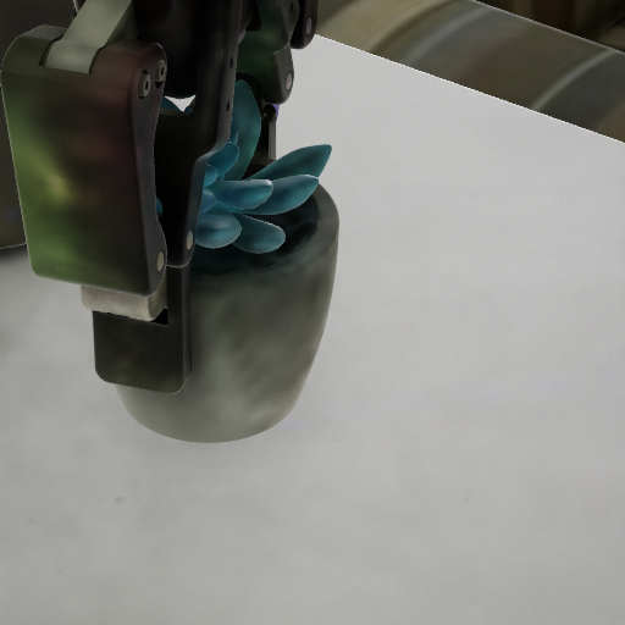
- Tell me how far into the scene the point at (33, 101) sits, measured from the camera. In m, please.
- ~0.417 m
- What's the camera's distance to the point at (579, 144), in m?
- ~0.688 m
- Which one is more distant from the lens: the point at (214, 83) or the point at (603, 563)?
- the point at (603, 563)
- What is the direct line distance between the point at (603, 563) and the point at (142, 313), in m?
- ~0.139 m
